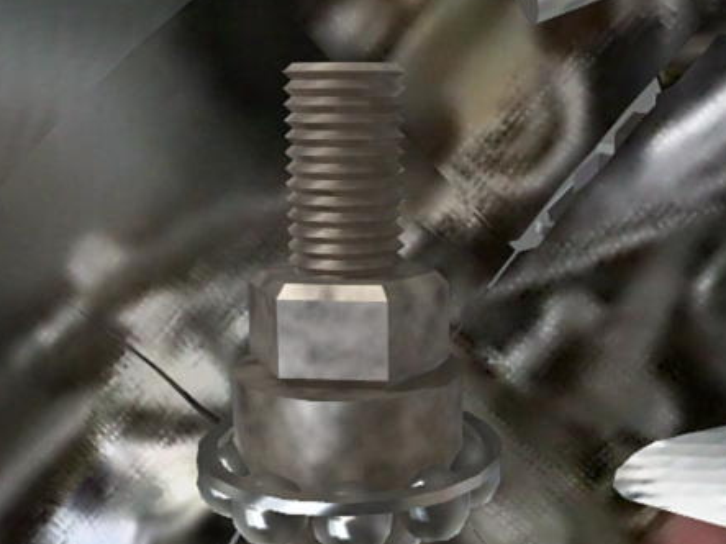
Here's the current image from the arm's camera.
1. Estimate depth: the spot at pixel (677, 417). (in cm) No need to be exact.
Maybe 11 cm.
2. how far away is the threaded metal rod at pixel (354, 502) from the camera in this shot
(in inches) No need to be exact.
Close to 3 in.
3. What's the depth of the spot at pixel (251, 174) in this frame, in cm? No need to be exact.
I'd estimate 11 cm.
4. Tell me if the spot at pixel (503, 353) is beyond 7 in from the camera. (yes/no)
No.
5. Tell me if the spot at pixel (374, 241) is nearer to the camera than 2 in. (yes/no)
No.
